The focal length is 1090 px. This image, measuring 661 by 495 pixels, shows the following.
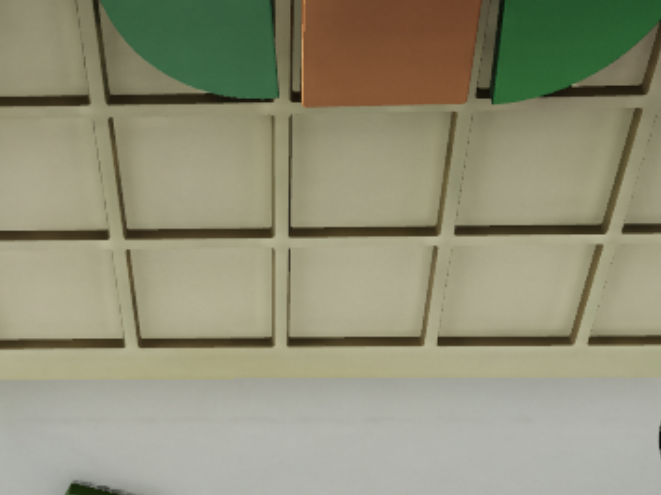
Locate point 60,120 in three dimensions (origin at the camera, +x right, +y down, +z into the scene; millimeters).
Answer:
(-44, -21, 177)

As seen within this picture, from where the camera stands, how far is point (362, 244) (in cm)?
19.7

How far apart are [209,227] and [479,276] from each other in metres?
0.051

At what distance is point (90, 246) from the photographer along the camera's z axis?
0.634ft

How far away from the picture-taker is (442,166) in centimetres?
18.9

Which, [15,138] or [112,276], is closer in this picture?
[15,138]

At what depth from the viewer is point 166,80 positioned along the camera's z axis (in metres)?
0.173

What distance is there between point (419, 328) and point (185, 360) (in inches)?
1.84

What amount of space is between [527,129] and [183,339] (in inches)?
3.06

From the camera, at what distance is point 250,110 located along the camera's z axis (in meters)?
0.175

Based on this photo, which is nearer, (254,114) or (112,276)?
(254,114)

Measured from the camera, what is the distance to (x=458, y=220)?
19.8 centimetres

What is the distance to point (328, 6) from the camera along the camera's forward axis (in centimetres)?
16.1

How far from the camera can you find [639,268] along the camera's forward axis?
0.209 m

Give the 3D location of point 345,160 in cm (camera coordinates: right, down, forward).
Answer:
(0.2, -1.5, 18.7)

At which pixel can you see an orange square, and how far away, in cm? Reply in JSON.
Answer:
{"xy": [432, 6], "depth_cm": 16.3}

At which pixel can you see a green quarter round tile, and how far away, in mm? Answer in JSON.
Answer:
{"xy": [229, 12], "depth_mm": 161}
